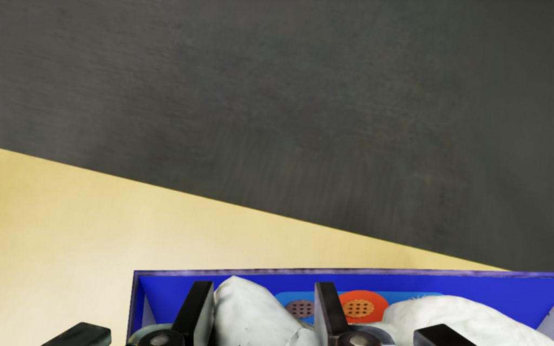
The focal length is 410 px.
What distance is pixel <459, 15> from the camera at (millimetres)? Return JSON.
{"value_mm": 1516}
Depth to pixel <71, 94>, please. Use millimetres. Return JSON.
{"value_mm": 1403}
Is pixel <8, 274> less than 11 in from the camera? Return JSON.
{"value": false}
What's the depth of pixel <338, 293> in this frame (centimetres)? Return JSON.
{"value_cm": 24}
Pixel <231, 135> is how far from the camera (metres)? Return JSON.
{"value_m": 1.34}
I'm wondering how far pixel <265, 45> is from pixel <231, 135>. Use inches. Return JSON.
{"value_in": 15}
